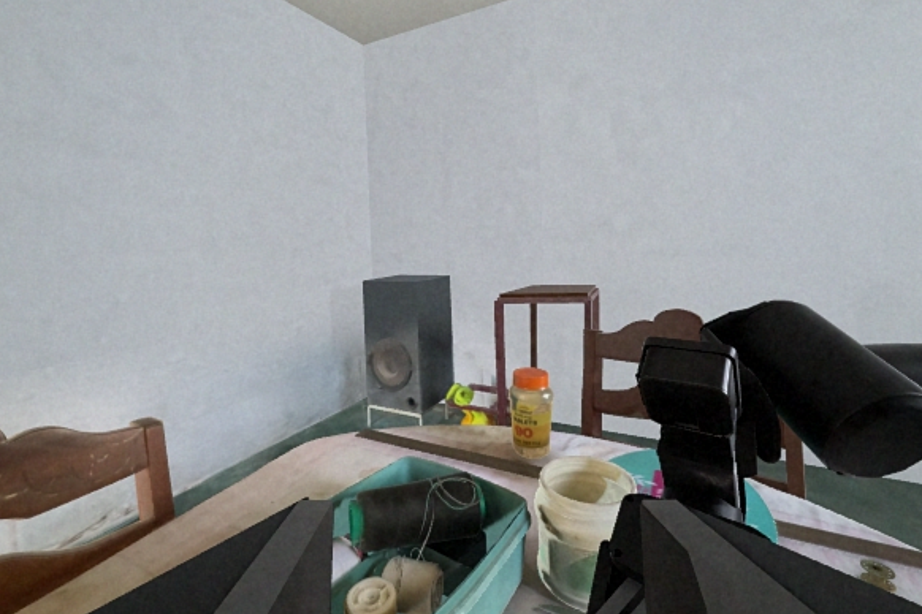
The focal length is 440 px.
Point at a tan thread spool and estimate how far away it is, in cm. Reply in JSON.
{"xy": [368, 605], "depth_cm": 30.4}
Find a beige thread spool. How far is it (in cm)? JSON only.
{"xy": [414, 573], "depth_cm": 34.1}
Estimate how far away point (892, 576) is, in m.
0.354
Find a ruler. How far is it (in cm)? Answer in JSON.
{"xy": [921, 559], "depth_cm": 38.5}
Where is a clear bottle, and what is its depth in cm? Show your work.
Location: (531, 426)
Opposite edges: (528, 458), (531, 387)
Size in the image = √((531 − 528)² + (458 − 387)²) = 71 px
Real size ≈ 9.4 cm
Depth = focal length × real size ÷ size in the image = 440 × 9.4 ÷ 71 = 58.3 cm
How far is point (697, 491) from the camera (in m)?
0.275
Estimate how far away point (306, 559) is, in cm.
6.4
